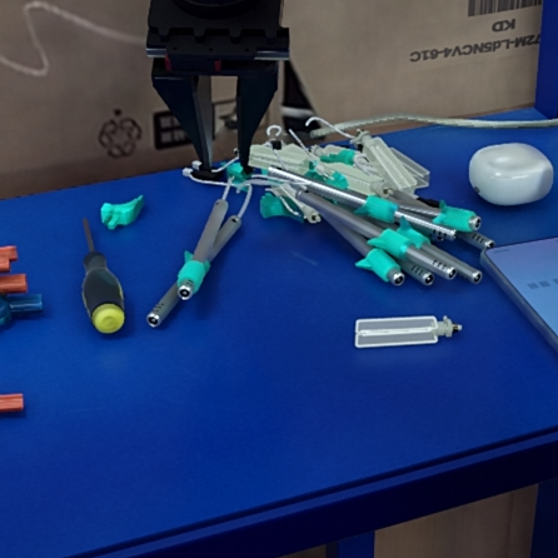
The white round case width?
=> about 56 mm
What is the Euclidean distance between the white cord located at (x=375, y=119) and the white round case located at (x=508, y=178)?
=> about 160 mm
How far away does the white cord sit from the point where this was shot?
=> about 1068 mm
